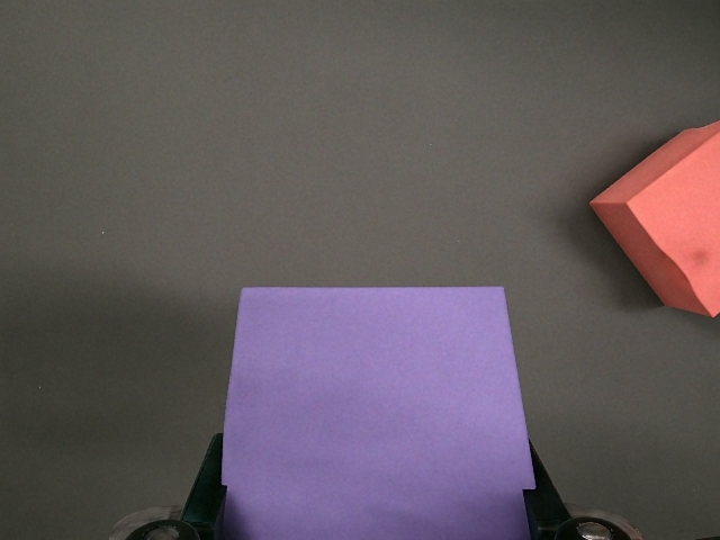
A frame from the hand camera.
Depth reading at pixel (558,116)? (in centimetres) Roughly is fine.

About 35 cm.

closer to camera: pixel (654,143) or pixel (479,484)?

Pixel (479,484) is closer.

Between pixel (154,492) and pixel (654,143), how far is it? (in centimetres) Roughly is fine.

Somewhere around 31 cm.

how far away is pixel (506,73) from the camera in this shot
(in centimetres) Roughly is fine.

34 cm.

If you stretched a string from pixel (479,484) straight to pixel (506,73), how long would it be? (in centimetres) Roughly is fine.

26 cm

